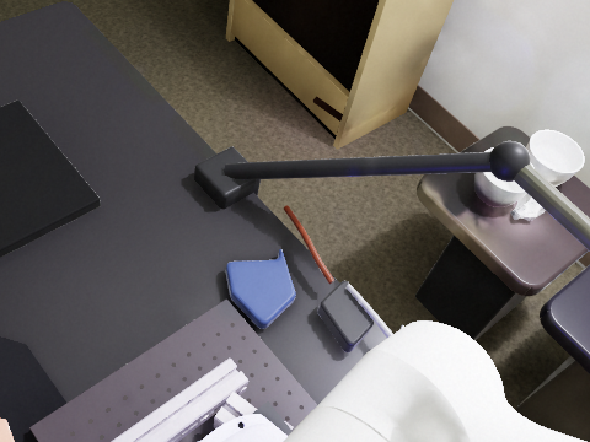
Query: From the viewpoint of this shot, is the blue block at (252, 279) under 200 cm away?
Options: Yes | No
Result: Yes
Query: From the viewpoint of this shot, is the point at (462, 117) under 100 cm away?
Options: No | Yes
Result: No
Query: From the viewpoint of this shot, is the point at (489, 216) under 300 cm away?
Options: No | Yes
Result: Yes
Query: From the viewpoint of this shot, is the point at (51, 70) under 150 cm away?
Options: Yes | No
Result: Yes
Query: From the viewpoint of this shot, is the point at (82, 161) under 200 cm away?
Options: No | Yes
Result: Yes
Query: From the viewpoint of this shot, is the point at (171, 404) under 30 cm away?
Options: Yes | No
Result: No
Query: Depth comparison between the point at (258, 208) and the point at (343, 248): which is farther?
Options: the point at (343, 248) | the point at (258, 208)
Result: the point at (343, 248)
